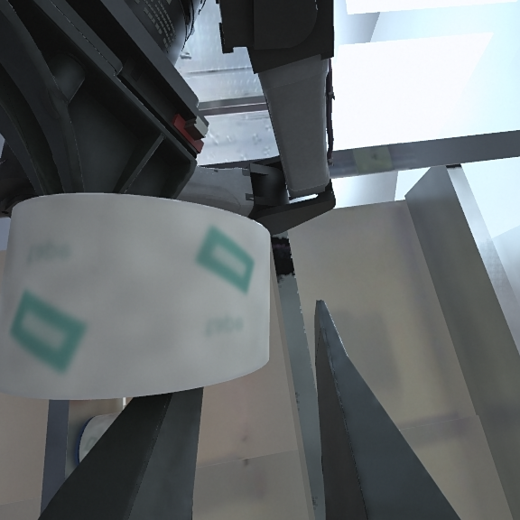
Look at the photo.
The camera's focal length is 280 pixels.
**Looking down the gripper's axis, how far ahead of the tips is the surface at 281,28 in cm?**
12.8

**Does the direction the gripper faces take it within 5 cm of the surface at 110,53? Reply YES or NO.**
NO

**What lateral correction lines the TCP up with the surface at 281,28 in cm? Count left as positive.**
-0.9

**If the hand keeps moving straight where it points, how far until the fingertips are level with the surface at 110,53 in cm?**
5.7

